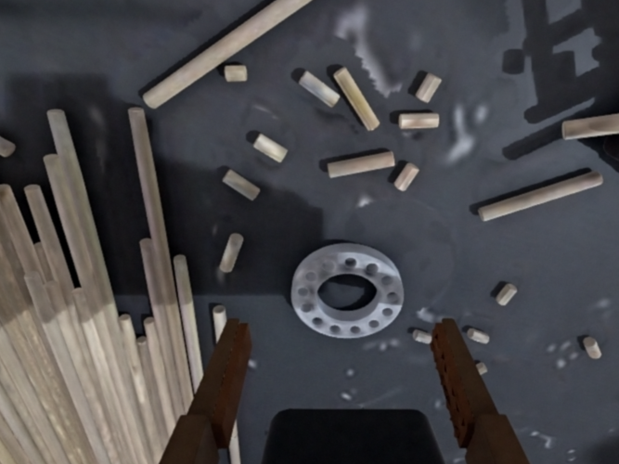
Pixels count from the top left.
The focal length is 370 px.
Query: Report the depth value at the long wooden stick @ (214, 57). Report lengths in centimetres. Just the number.
Result: 10.2
Query: Is the spot at pixel (146, 73) located more distant from the camera compared to the spot at pixel (371, 214)?
Result: Nope
Query: How far does the camera sit from the spot at pixel (57, 444) (centimetres)? Just the number.
Result: 19.4
Query: Hey, which is nearer the camera, the spot at pixel (6, 253) or the spot at pixel (289, 117)?
Result: spot at pixel (289, 117)
Query: how far between the long wooden stick @ (214, 57) and the spot at pixel (57, 444)
Report lengths in centimetres. Just the number.
Result: 19.9
